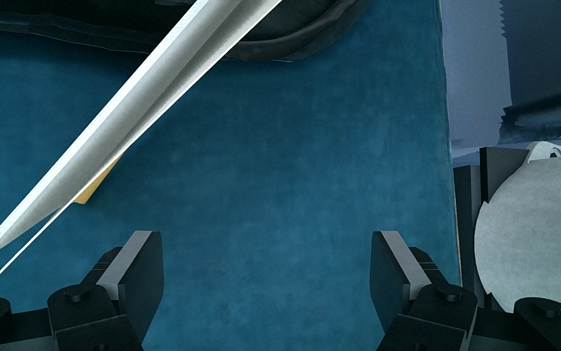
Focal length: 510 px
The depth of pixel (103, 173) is 33 centimetres.
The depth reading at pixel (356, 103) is 41 centimetres.
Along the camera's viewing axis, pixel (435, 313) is 10 centimetres out.
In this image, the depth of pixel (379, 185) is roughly 41 centimetres.
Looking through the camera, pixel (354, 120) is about 41 centimetres away.
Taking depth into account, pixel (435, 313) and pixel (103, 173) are 27 centimetres apart.
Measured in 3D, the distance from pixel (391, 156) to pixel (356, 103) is 5 centimetres.
